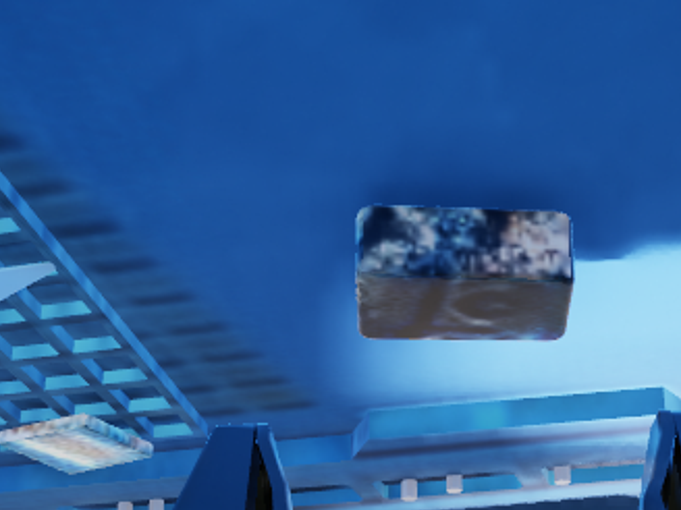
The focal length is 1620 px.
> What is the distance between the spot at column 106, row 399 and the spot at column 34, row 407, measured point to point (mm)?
11 mm
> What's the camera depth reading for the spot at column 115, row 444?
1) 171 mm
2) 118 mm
1) 171 mm
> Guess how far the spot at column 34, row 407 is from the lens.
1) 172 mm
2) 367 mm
1) 172 mm
